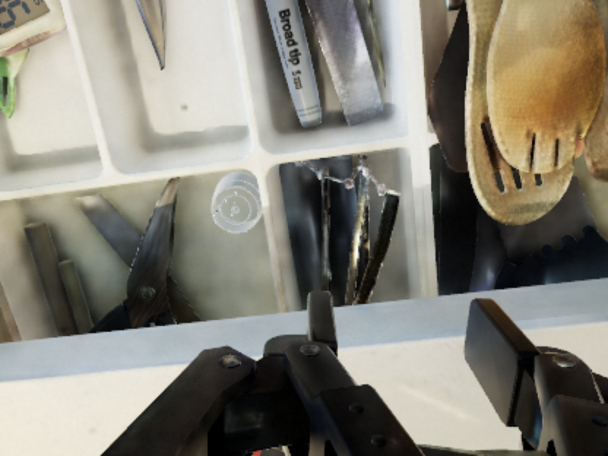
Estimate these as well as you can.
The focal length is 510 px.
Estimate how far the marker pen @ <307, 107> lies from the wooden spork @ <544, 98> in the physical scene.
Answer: roughly 13.3 centimetres
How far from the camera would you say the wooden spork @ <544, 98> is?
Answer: Its depth is about 26.2 centimetres.
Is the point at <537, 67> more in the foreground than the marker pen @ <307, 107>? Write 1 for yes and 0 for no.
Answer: 1
